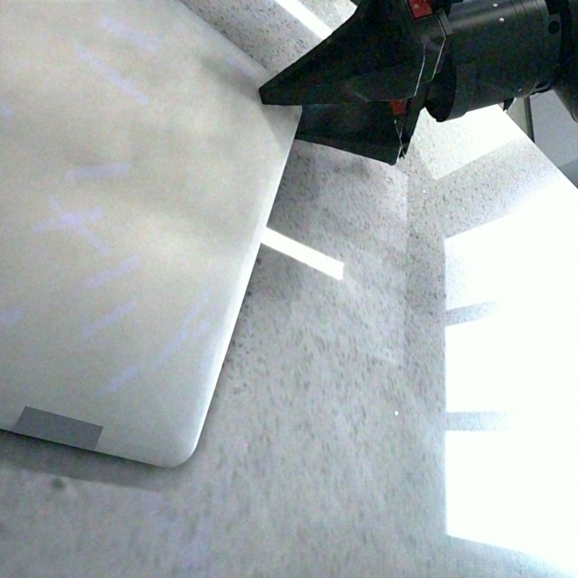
* **nearer item, the point at (493, 404) vs the point at (86, 27):** the point at (86, 27)
* **point-to-point distance the point at (324, 31)–the point at (493, 404):** 0.331 meters
* **camera depth of the point at (324, 31):** 0.345 meters
* **distance camera to the point at (550, 391):** 0.425 meters
* **range the point at (193, 192) to the point at (195, 122):** 0.037 meters
* **the point at (488, 69) depth estimate:** 0.224 meters
